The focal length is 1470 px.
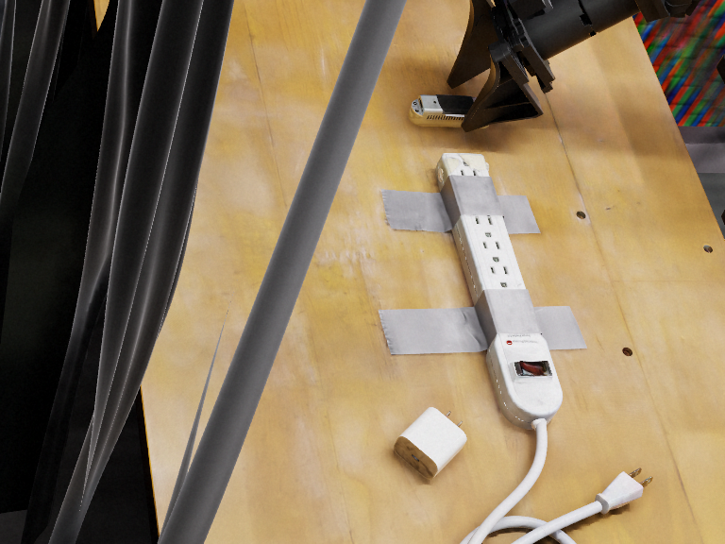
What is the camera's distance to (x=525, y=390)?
1238 mm

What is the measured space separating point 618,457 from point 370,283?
0.863 feet

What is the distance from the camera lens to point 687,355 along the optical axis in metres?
1.350

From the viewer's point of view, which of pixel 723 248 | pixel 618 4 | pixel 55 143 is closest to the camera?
pixel 55 143

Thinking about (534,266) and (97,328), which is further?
(97,328)

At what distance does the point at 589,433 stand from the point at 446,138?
0.340 m

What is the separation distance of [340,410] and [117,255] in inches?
19.68

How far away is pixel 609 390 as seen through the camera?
4.265 feet

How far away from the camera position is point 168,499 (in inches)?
44.07

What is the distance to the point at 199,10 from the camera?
0.637 m

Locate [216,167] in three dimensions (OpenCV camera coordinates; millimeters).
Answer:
(-133, -95, 1337)

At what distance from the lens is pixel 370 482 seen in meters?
1.177

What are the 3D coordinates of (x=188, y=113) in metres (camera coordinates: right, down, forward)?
(-0.091, -0.083, 0.768)

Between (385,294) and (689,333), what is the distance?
0.294 m

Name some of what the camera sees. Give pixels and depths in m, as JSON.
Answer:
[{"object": "white charging adapter", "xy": [429, 450], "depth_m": 1.175}, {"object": "white power strip", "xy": [533, 403], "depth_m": 1.233}, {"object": "duct tape", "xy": [561, 331], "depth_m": 1.325}]

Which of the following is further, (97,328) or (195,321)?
(97,328)

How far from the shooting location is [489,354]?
4.175 ft

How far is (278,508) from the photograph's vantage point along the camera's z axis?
1.140m
